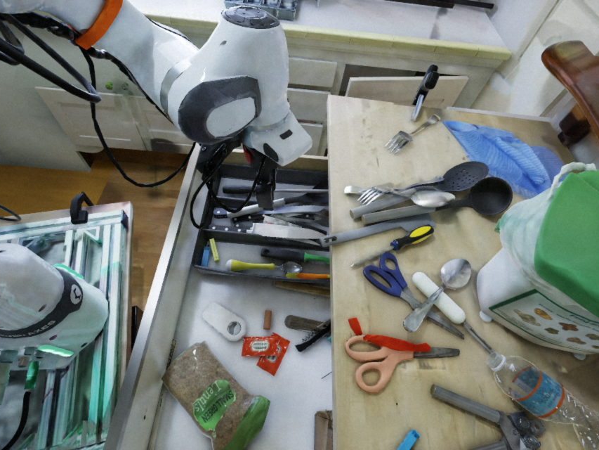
| measured depth of the surface at [581, 50] | 84.0 cm. |
| measured depth of the crushed plastic bottle at [515, 380] | 47.3 cm. |
| measured depth of the white bucket at [593, 231] | 40.9 cm. |
| measured depth of the food bag at [244, 417] | 56.6 cm. |
| measured depth of the metal can opener at [527, 440] | 45.7 cm. |
